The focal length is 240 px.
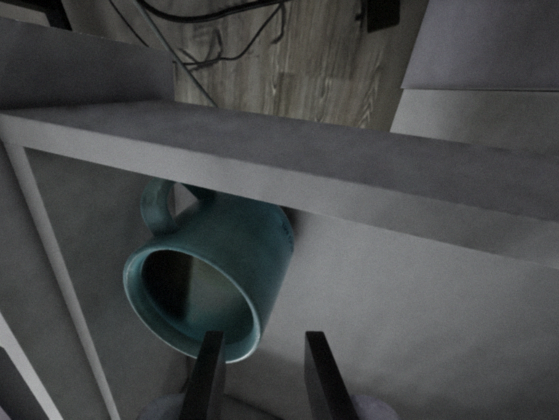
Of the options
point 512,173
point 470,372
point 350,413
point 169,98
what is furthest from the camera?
point 470,372

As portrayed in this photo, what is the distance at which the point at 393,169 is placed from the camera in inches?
3.20

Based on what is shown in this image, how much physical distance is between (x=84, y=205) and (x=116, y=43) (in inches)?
3.74

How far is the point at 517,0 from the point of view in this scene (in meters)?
0.264

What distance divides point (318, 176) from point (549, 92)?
22.6cm

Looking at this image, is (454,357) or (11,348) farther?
(454,357)

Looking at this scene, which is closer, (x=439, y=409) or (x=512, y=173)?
(x=512, y=173)

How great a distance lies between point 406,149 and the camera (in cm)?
11.3

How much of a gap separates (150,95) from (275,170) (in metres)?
0.150

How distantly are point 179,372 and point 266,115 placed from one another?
1.054 ft

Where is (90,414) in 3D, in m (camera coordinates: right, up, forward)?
(-0.148, -0.158, 0.177)

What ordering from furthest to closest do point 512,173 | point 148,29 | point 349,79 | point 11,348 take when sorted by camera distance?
point 148,29, point 349,79, point 11,348, point 512,173

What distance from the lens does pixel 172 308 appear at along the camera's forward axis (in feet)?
0.503

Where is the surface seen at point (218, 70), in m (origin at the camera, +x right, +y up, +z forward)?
(-0.209, 0.467, 0.801)

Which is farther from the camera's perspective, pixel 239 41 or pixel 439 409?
pixel 239 41

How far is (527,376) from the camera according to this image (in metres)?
0.197

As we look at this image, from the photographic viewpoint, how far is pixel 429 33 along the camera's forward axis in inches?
21.78

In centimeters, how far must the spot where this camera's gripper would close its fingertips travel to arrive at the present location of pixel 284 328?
15.2

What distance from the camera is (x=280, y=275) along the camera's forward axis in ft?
0.472

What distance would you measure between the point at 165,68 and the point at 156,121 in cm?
10.1

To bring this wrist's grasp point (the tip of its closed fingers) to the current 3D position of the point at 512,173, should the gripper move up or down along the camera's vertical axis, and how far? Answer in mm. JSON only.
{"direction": "up", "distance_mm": 70}

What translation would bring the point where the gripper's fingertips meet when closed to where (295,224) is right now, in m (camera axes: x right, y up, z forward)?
(0.017, 0.046, 0.088)

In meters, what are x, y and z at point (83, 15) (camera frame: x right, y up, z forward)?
(-0.710, 0.700, 0.817)

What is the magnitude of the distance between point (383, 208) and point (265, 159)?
1.41 inches

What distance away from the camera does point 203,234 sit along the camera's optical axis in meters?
0.115

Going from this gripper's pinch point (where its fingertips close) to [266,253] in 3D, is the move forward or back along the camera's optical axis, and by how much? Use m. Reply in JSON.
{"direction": "forward", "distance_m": 0.034}

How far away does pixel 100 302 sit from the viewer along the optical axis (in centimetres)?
14.7
